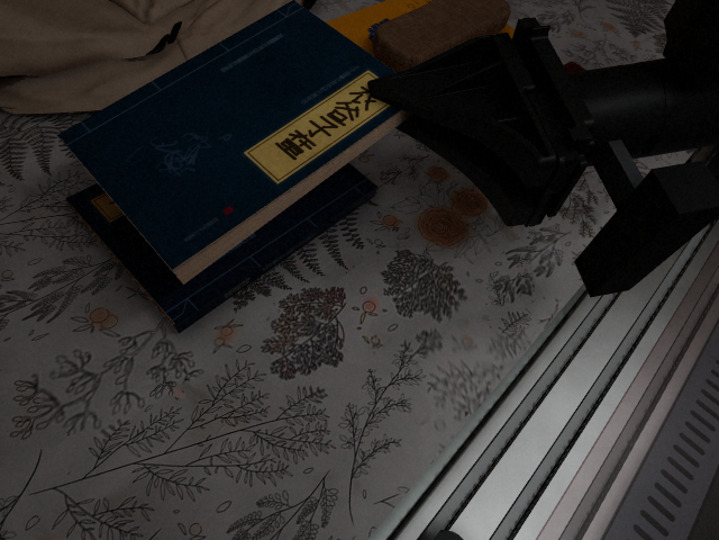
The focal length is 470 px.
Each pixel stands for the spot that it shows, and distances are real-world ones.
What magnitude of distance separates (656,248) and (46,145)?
0.421 m

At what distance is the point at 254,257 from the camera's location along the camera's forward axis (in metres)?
0.321

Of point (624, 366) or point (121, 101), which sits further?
point (624, 366)

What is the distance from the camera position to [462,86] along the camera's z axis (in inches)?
10.91

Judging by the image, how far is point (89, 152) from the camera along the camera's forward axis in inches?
10.78

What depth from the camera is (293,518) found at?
9.88 inches

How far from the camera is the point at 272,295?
321 millimetres

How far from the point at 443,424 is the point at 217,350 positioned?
14.9cm

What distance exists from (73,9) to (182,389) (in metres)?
0.359

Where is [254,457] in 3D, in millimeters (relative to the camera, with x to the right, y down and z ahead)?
(-60, 106, 264)

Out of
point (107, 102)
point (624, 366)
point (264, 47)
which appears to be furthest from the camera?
point (107, 102)

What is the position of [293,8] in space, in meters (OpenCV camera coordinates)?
(-0.047, -0.186, 0.331)

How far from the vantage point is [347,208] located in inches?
14.13

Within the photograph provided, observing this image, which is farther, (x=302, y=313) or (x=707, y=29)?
(x=302, y=313)

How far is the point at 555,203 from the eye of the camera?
272mm

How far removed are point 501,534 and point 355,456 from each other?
9.6cm

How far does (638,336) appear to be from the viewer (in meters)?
0.361
